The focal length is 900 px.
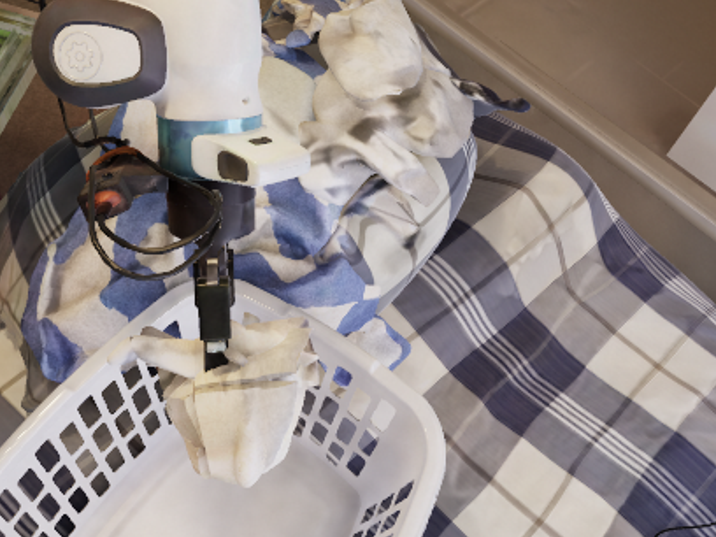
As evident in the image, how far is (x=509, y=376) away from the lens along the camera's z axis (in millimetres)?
1362

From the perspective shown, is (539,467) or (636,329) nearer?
(539,467)

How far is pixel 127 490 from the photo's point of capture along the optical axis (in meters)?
1.20

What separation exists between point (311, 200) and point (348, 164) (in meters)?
0.07

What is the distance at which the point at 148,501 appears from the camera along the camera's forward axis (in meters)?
1.19

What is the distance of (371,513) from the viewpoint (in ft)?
4.11

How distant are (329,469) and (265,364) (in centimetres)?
49.7

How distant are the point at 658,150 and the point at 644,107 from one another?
0.12m

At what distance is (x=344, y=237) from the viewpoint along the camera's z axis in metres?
1.12

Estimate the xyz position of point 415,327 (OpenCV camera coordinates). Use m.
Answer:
(0.088, 0.090, 1.390)

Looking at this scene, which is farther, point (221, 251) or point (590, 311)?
point (590, 311)

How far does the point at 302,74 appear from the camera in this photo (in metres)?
1.12

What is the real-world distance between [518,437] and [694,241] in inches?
38.35

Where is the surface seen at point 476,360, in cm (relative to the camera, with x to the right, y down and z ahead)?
(18.1, 14.1, 138.4)

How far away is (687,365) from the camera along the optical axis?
1392 millimetres

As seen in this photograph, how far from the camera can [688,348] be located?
4.625 ft

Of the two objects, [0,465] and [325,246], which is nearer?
[0,465]
